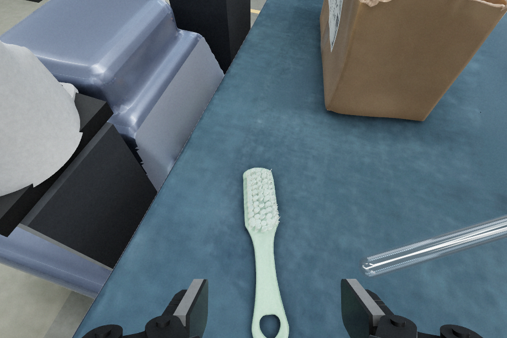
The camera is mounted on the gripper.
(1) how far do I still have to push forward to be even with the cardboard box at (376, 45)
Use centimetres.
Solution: About 12.6 cm, forward only.
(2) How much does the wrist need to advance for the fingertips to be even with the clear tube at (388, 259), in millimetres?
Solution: Close to 112 mm.
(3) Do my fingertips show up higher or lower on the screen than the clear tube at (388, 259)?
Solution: In the frame, the fingertips appear lower than the clear tube at (388, 259).
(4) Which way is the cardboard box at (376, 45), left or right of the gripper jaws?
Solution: The answer is right.
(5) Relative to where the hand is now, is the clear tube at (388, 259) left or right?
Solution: Pretty sure it's right.
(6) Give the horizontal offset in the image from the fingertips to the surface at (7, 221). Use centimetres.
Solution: Best guess: 25.3 cm left.
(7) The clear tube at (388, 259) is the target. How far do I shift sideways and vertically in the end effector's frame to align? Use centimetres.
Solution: You'd move 10.7 cm right and 1.8 cm down.
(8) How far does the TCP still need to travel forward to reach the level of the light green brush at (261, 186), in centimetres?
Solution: About 16.0 cm.
